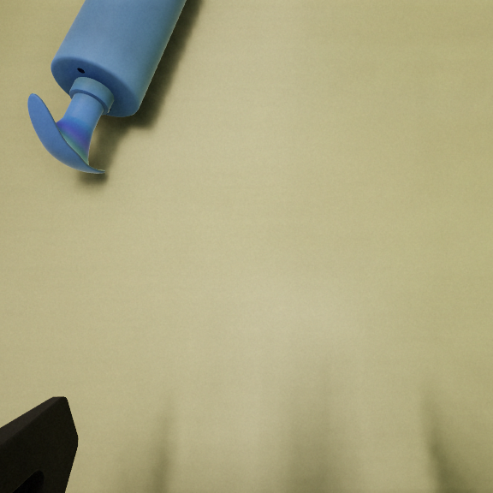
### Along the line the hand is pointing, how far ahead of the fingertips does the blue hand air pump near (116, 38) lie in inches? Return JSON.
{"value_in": 5.9}

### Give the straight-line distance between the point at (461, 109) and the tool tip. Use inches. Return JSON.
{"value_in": 7.8}

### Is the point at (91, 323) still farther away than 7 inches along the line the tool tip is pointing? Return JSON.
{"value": false}

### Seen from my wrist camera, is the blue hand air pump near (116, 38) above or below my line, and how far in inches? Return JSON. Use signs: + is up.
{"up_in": 2.9}

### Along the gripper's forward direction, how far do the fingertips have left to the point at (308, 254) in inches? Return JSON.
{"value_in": 4.6}

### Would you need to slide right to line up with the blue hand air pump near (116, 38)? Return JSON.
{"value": false}

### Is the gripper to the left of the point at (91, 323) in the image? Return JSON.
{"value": false}

